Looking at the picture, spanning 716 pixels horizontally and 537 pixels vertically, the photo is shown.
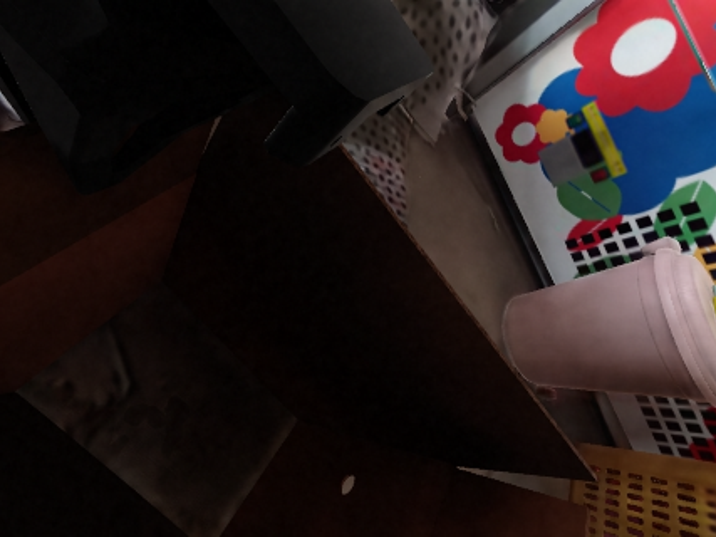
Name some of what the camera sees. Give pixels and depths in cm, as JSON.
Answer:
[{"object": "pink plastic bucket", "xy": [602, 314], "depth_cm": 60.6}, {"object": "pink bucket lid", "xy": [679, 299], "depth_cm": 52.5}]

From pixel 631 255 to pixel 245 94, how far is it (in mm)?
926

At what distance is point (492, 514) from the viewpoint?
182 millimetres

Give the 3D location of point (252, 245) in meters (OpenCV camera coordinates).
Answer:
(-0.064, -0.013, 0.185)

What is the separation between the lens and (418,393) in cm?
19.1

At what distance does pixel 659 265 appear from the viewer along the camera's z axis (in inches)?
22.18

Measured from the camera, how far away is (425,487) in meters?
0.221

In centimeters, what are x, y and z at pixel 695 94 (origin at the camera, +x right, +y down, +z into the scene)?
(61.4, -31.8, 60.7)

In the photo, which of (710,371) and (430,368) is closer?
(430,368)

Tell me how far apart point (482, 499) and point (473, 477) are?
0.014 m

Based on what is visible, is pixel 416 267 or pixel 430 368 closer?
pixel 416 267

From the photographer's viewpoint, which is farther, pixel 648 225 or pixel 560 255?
pixel 560 255

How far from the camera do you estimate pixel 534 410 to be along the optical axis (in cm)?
15.5

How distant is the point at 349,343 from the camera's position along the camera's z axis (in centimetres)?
19.4

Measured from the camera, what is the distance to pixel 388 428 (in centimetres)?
24.8

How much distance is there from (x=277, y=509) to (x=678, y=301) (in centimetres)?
65.0

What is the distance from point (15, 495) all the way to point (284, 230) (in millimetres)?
189

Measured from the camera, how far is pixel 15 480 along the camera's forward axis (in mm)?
159
